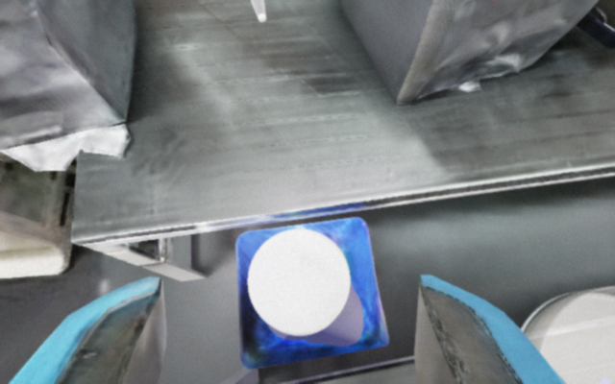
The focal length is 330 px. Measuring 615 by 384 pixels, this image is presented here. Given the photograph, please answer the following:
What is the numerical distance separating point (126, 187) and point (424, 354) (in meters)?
0.159

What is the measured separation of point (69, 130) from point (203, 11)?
0.113 m

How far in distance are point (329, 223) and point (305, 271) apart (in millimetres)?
57

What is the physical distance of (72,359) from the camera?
0.232 ft

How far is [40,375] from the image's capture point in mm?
65

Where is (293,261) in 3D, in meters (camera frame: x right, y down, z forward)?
(-0.005, 0.026, 0.125)

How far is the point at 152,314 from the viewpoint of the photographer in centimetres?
9.2

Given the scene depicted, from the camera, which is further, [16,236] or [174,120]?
[16,236]

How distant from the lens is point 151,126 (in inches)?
7.36

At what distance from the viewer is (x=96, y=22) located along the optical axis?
16.2 cm

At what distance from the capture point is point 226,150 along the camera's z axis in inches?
7.14

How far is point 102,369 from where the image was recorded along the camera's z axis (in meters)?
0.069

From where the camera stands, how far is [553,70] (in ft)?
0.669

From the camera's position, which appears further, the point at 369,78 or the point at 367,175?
the point at 369,78

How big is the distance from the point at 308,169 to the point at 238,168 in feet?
0.124

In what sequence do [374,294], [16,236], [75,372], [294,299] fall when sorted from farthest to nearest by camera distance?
[16,236]
[374,294]
[294,299]
[75,372]

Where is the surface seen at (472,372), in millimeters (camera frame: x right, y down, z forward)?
(32, 35, 64)

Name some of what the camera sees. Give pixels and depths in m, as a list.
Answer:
- white bottle cap [316, 275]: 0.123 m
